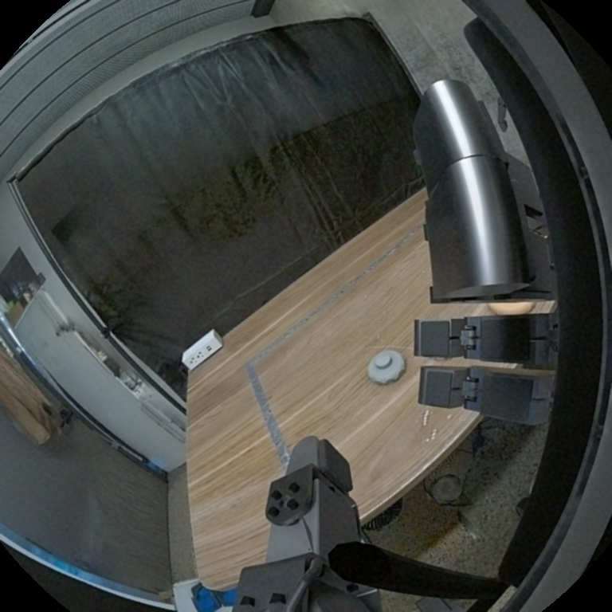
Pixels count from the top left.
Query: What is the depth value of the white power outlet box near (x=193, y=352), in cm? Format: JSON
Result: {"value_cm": 78}
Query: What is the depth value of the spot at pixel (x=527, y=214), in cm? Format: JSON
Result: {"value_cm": 6}
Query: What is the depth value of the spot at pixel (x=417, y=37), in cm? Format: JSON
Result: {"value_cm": 65}
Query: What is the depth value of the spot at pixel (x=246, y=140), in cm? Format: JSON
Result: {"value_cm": 70}
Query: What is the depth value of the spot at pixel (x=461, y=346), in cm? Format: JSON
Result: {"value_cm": 14}
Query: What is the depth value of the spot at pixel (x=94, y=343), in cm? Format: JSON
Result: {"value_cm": 127}
